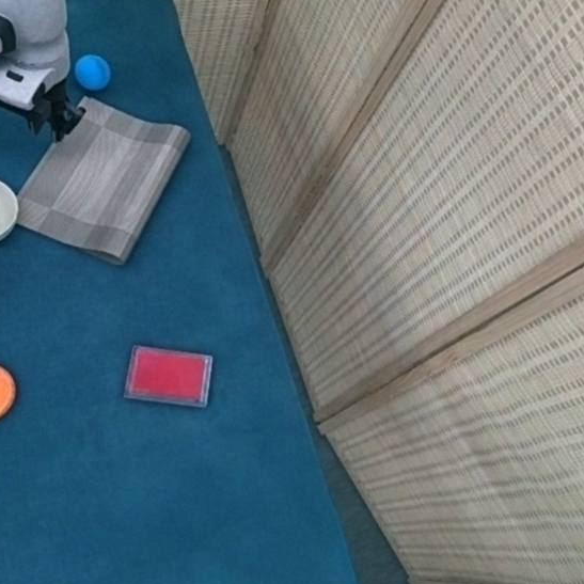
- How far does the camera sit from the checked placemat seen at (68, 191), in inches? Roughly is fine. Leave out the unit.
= 41
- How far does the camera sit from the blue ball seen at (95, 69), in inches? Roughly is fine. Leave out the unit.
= 43
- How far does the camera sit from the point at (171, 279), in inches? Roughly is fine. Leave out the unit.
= 41
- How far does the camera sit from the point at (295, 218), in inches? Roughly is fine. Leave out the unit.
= 63
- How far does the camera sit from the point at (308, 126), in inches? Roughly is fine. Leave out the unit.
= 57
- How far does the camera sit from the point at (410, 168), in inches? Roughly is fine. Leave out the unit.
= 43
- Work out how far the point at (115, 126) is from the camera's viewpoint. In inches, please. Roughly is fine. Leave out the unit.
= 44
